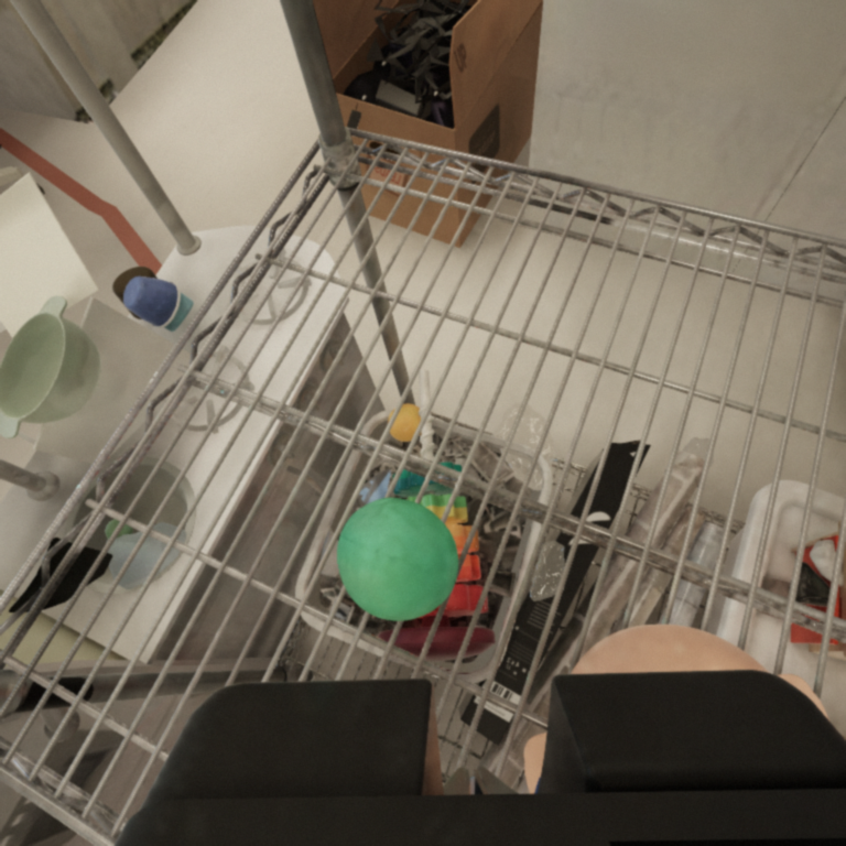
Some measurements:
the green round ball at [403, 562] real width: 6.5 cm
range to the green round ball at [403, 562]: 27.8 cm
